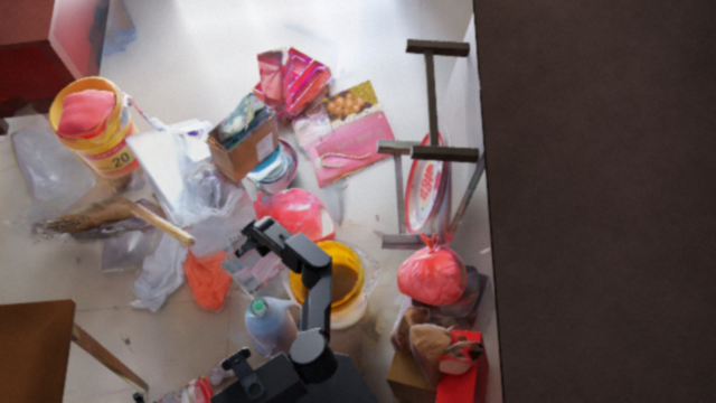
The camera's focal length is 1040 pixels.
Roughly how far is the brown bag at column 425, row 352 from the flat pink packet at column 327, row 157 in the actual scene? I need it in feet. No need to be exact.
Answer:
4 feet
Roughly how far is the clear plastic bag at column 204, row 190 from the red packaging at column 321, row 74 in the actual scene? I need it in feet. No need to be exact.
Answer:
3 feet
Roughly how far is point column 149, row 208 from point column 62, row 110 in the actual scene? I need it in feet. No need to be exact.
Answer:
2 feet
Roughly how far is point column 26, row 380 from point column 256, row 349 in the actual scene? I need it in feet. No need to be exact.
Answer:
3 feet
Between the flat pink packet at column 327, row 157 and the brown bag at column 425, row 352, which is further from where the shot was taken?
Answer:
The flat pink packet
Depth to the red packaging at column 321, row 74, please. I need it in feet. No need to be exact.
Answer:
14 feet
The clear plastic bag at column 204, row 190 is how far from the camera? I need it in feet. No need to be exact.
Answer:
13 feet
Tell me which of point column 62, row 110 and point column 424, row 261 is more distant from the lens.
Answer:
Point column 62, row 110
